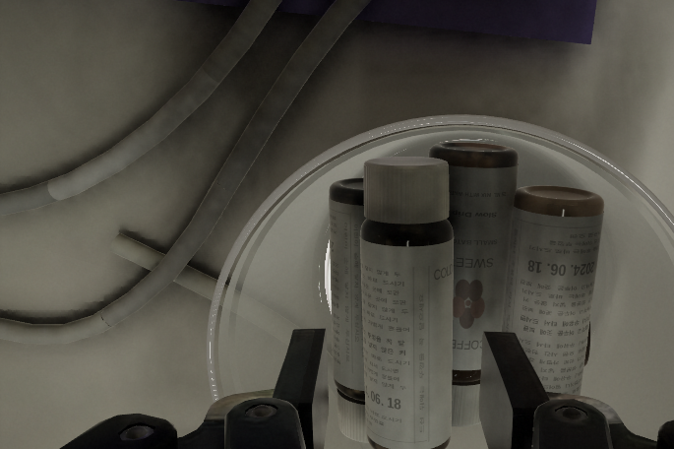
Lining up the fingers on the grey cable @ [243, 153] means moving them 4.6 cm to the left and 4.1 cm up.
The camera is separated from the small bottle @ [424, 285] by 16.4 cm.
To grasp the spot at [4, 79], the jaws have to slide left.
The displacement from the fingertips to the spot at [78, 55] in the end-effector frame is 10.5 cm to the left, 6.9 cm up and 9.6 cm forward.
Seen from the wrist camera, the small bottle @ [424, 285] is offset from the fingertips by 0.6 cm to the right.
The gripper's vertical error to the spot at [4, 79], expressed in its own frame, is 6.1 cm up.
